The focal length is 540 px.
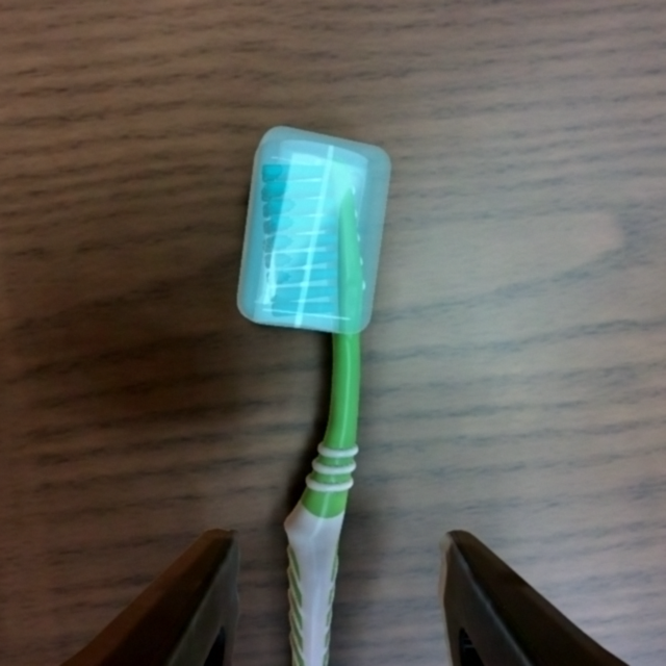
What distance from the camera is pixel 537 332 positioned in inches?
4.69

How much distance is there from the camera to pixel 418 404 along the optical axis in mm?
119

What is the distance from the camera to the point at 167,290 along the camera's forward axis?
0.381 feet

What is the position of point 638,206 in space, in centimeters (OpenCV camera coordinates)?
(6.7, -2.8, 11.8)

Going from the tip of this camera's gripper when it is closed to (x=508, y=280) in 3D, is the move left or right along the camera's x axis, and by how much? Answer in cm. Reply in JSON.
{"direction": "right", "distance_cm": 3.8}

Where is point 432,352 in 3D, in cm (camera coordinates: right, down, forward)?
(2.2, 0.4, 11.9)

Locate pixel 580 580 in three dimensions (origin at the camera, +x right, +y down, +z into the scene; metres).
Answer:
(0.056, 0.056, 0.123)

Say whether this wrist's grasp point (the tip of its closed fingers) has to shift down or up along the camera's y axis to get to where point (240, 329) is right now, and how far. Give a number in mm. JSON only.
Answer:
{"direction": "up", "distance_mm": 41}

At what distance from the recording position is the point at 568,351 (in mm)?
120

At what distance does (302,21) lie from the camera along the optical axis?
0.113 meters

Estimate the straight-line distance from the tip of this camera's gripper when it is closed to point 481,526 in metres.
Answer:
0.045

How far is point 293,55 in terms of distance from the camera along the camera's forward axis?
0.373 feet

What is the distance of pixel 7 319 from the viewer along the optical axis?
115 millimetres

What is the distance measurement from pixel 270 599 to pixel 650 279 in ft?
0.363

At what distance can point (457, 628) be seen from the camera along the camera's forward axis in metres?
0.081

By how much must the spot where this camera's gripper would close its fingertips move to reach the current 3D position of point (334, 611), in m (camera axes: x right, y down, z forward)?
(0.000, 0.022, 0.031)

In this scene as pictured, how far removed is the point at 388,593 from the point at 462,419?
4.3cm

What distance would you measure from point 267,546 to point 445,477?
0.140ft

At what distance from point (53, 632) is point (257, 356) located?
0.076 m

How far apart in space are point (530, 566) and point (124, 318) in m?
0.106

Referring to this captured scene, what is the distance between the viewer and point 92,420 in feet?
0.385

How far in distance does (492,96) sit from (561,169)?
2.2cm
